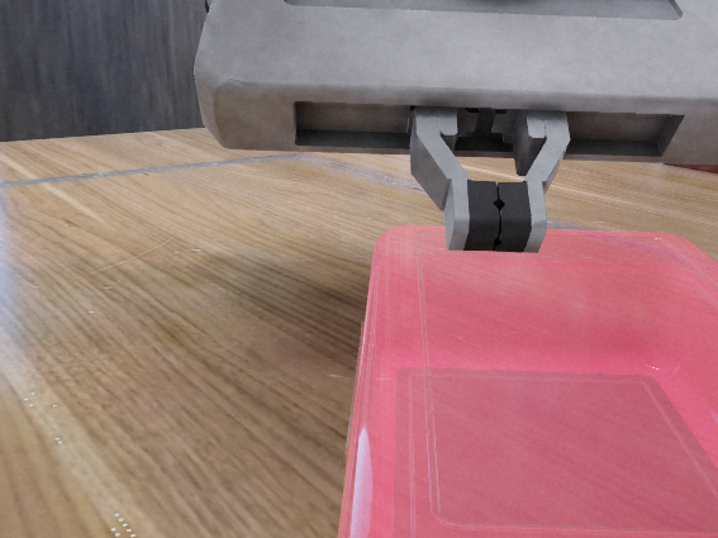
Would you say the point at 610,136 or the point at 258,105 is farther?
the point at 610,136

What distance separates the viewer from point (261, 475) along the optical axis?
237mm

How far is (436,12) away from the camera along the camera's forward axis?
278 millimetres

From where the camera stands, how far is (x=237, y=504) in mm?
223

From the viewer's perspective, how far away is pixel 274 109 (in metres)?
0.266

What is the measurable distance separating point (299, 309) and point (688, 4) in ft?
0.677

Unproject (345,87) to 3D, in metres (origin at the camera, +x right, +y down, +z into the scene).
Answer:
(-0.005, -0.060, 0.259)

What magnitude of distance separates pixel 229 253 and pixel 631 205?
31.2 cm

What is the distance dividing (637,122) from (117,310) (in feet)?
0.785

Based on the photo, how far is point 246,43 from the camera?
0.266 metres

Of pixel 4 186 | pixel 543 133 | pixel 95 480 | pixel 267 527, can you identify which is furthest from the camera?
pixel 4 186

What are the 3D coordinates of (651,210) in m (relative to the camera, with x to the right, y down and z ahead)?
(0.214, -0.043, 0.573)

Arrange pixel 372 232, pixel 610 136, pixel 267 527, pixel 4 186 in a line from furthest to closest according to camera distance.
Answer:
pixel 4 186
pixel 372 232
pixel 610 136
pixel 267 527

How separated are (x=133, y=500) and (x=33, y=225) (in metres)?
0.329

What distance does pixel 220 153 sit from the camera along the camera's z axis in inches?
30.38

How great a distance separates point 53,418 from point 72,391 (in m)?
0.020

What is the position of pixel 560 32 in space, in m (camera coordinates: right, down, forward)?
(0.071, -0.083, 0.275)

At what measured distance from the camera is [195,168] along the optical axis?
69.5cm

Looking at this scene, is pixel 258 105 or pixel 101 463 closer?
pixel 101 463

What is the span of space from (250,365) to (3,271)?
0.599ft

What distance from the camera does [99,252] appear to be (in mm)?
452

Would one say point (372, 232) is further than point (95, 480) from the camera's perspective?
Yes

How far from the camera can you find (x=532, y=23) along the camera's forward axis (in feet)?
0.907
